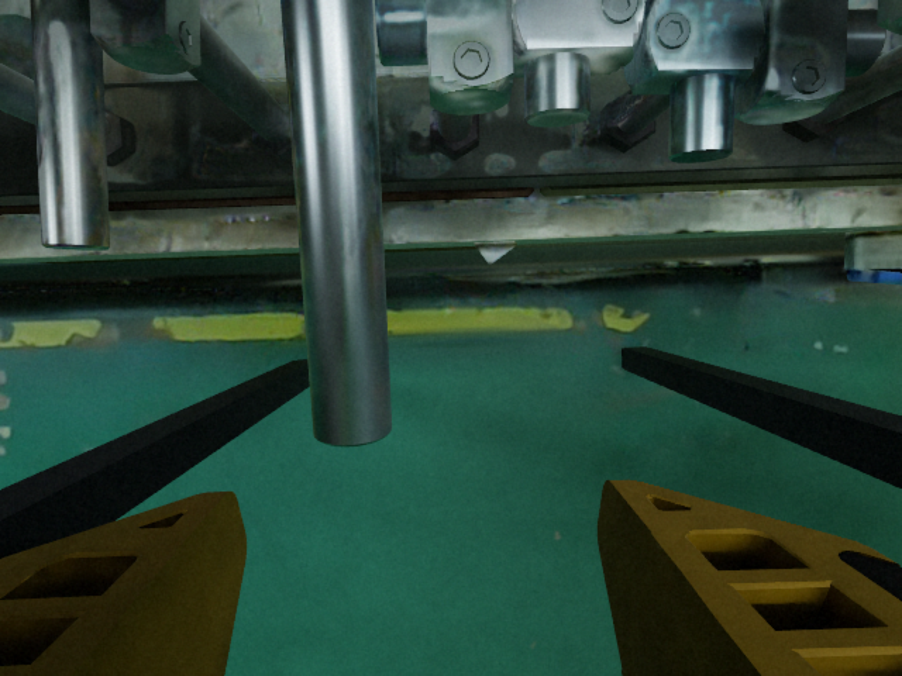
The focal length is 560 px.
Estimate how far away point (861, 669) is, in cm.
5.1
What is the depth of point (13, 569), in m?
0.067
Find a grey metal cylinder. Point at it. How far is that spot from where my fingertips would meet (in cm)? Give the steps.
Where the fingertips would meet: pixel (423, 503), depth ≈ 9.6 cm
Grey metal cylinder: pixel (333, 103), depth ≈ 14.7 cm
Ahead = object depth - fingertip depth = 14.7 - 9.6 = 5.1 cm
Right of the fingertips ≈ -2.6 cm
Down from the fingertips ≈ -8.9 cm
Distance = √(ahead² + right² + down²) = √(5.1² + (-2.6)² + (-8.9)²) = 10.6 cm
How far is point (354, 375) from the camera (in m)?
0.163
